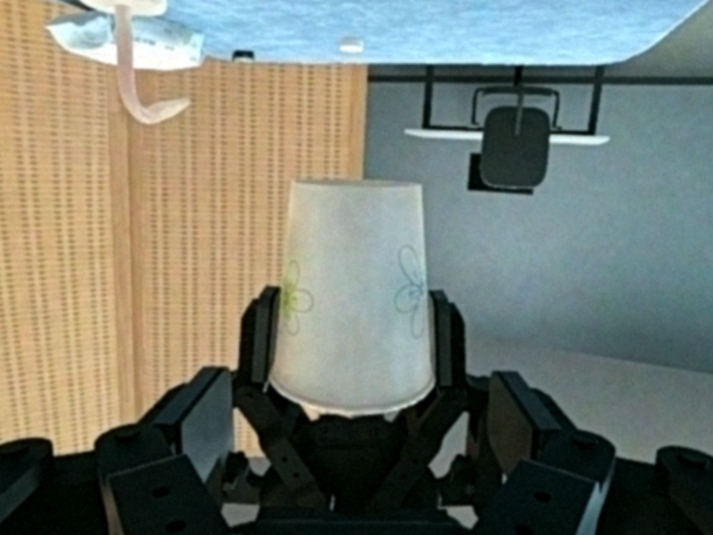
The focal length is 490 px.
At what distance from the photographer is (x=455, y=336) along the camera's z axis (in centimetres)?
21.0

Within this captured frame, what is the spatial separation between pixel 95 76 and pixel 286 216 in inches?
18.93

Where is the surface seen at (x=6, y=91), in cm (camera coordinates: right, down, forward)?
(-66.8, -34.0, 97.0)

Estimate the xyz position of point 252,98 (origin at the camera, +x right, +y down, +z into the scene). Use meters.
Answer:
(-0.226, -0.375, 1.092)

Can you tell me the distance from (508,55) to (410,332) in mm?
686

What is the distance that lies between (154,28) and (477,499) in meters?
0.668

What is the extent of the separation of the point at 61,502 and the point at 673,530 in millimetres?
113

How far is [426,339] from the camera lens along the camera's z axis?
0.674ft

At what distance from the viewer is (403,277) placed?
18.8cm

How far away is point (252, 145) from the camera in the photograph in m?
1.115

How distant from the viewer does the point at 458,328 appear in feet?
0.683

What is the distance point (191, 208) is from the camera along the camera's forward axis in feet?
3.716

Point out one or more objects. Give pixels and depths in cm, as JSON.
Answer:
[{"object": "white paper cup", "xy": [381, 314], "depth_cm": 18.5}]

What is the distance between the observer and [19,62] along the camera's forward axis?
971 millimetres

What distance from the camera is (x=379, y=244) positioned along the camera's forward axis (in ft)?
0.595
